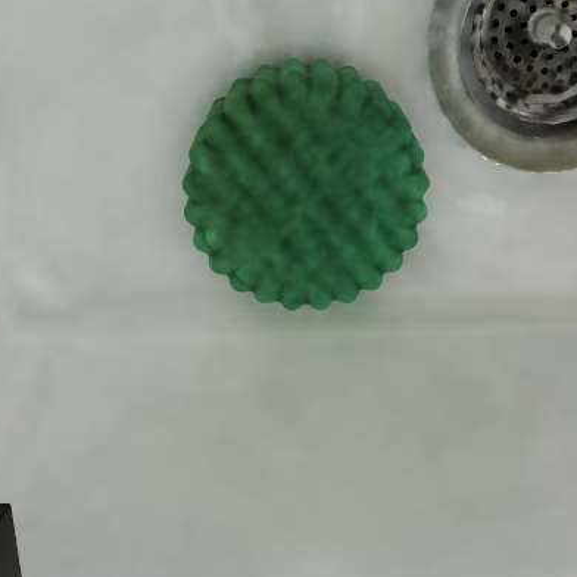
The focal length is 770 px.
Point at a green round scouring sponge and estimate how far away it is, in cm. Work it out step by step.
Location: (302, 165)
Edge pixels: (182, 183), (429, 183)
Span in pixels = 429 - 182 = 247 px
Real span ≈ 9.4 cm
Depth = focal length * real span / span in pixels = 770 * 9.4 / 247 = 29.3 cm
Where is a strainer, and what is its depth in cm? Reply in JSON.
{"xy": [537, 15], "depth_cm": 34.6}
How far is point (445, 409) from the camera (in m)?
0.303
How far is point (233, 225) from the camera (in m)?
0.301
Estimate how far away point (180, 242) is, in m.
0.349
